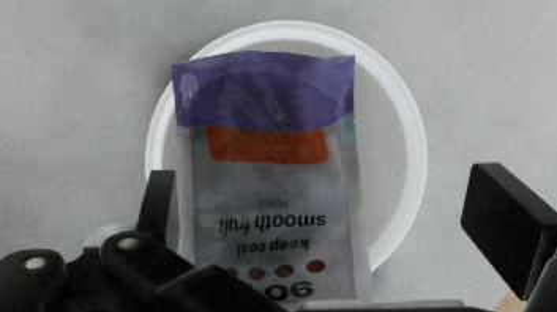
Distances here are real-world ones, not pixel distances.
### How far is the spot at pixel (x=160, y=194) located from the spot at pixel (x=524, y=27)?
Approximately 7.0 inches

### Work out how far the spot at pixel (x=21, y=202) is from the camera's viewpoint.
Approximately 9.0 inches

### What's the camera depth reading for the spot at pixel (x=228, y=60)?
Approximately 8.1 inches

### Measure the straight-line distance from the spot at pixel (x=475, y=281) to the spot at pixel (x=228, y=60).
Approximately 5.5 inches

### Ranking the spot at pixel (x=160, y=194) and the spot at pixel (x=526, y=169) by distance from the camera, which comes out farther?
The spot at pixel (x=526, y=169)

### depth of the spot at pixel (x=475, y=281)
Approximately 9.2 inches

### Tell me the distance from the camera to the spot at pixel (x=524, y=27).
Approximately 9.4 inches

### Is the gap between the camera and the spot at pixel (x=108, y=145) smaller than 15 inches?
Yes

